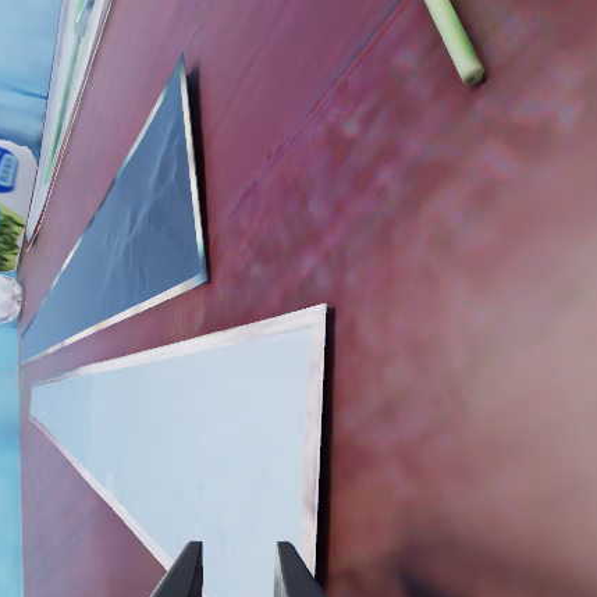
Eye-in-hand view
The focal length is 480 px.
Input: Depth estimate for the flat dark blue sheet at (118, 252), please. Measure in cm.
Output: 29.0 centimetres
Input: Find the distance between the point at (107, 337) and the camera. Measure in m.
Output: 0.303 metres
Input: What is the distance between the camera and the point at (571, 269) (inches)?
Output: 3.8 inches
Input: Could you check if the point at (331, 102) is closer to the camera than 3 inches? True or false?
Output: false
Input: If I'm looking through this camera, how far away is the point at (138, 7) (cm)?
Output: 32.0 centimetres
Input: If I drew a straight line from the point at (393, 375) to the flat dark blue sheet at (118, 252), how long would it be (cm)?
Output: 21.9 centimetres
